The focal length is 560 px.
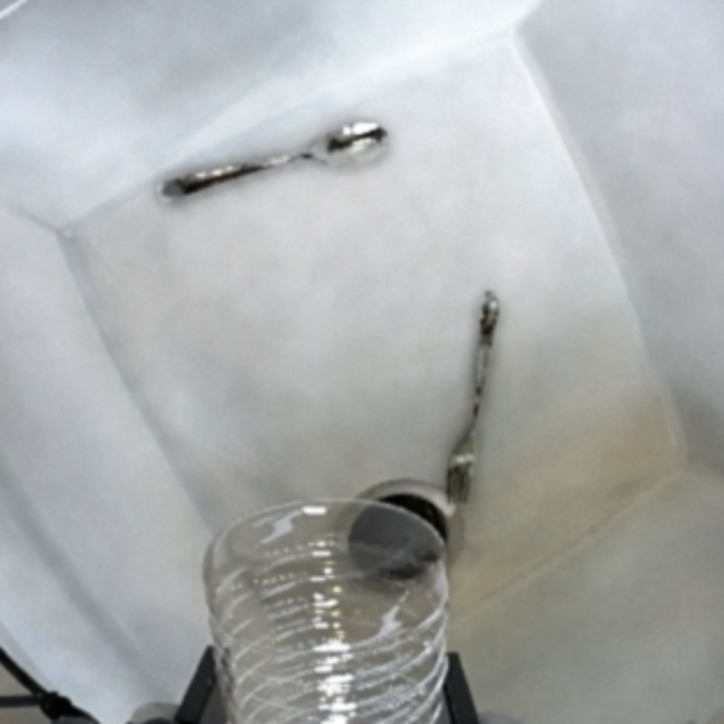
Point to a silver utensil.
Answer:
[332, 149]

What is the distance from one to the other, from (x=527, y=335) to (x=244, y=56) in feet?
1.015

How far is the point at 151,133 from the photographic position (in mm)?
293

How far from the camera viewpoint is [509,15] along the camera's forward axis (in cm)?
36.1

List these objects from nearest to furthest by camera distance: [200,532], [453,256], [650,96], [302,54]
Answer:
1. [302,54]
2. [650,96]
3. [200,532]
4. [453,256]

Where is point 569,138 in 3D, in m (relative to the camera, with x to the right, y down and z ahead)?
(0.174, -0.182, 0.415)

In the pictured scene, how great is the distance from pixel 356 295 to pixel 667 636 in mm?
358

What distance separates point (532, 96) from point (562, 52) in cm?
5.4

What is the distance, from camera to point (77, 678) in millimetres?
175

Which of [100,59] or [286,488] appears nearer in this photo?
[100,59]

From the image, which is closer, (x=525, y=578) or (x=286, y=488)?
(x=286, y=488)

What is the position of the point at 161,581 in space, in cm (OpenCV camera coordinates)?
(-10.3, 11.6, 26.4)

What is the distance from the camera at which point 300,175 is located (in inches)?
15.43

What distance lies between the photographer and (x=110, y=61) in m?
0.199

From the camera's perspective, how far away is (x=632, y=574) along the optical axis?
1.381 feet

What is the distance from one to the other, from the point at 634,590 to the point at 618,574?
1.06 inches

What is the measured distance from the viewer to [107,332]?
38.0 cm

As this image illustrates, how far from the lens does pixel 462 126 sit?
16.03 inches
